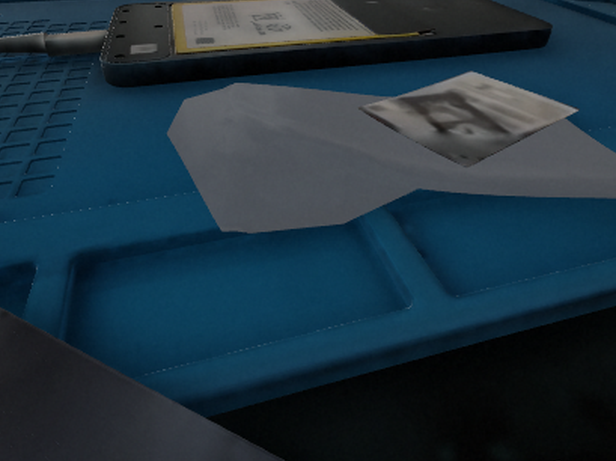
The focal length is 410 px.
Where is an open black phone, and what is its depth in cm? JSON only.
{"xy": [158, 44], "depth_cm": 14.0}
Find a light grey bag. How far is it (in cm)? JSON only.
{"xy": [238, 172], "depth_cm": 8.4}
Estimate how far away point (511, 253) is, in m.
0.074
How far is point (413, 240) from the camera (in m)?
0.077
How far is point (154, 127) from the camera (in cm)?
11.0
